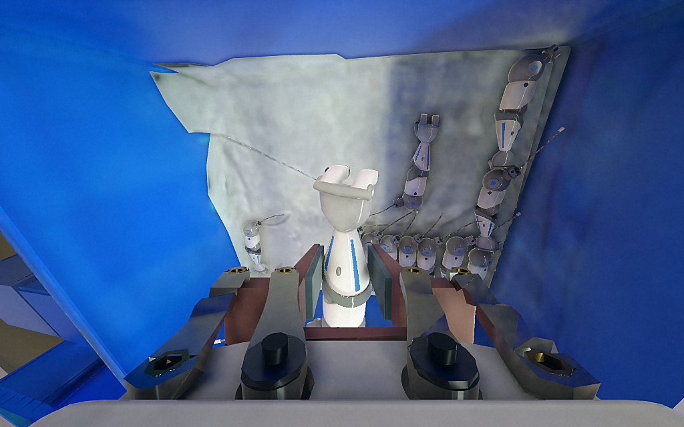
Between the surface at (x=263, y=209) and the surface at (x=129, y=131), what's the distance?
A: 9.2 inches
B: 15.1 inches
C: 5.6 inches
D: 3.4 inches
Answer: A
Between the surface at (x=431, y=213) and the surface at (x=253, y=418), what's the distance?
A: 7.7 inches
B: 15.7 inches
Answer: B
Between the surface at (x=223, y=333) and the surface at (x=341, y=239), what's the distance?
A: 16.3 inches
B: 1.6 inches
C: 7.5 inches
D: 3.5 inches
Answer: A
